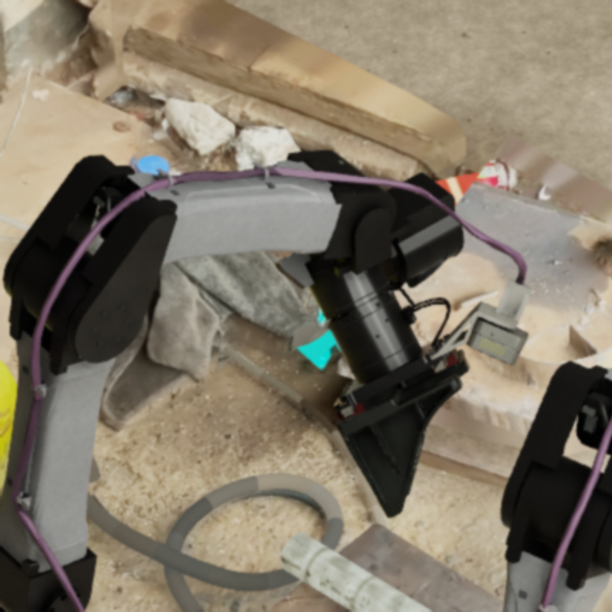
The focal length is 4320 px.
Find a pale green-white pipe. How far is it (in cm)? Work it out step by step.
Position in the image: (359, 592)
Opposite edges: (342, 604), (363, 569)
Size in pixels = sqrt((363 - 342)^2 + (604 - 569)^2) = 41 px
Actual size ≈ 3.2 cm
Depth = focal length * actual size / size in pixels = 4320 * 3.2 / 41 = 337.2 cm
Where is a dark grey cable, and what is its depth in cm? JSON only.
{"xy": [326, 499], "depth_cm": 360.1}
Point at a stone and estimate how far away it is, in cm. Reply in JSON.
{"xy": [204, 140], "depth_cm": 392.0}
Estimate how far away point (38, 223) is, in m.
3.158
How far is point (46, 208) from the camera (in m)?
3.159
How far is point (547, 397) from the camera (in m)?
3.028
